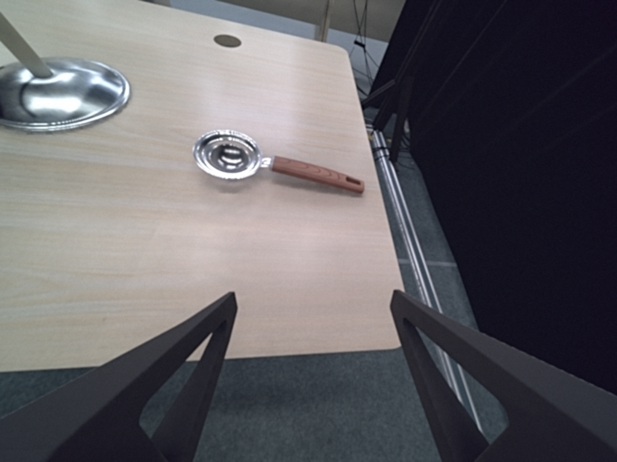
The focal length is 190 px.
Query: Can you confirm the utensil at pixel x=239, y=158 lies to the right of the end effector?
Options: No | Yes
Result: No
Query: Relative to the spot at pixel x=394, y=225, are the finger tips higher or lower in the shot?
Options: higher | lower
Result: lower
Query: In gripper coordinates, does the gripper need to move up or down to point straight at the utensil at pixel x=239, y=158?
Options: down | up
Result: up
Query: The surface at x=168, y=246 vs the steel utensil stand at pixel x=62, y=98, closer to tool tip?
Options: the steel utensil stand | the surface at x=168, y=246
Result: the surface at x=168, y=246
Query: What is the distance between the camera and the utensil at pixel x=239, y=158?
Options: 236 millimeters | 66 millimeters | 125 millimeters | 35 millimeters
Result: 236 millimeters
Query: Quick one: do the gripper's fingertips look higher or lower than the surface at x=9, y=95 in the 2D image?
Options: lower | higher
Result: lower
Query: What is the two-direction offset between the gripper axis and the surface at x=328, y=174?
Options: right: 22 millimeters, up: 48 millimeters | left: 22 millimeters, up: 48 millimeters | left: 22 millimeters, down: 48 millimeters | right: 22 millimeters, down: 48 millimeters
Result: right: 22 millimeters, up: 48 millimeters
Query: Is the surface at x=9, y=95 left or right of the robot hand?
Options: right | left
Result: left
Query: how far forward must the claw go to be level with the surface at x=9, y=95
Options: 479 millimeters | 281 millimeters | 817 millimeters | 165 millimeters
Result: 165 millimeters
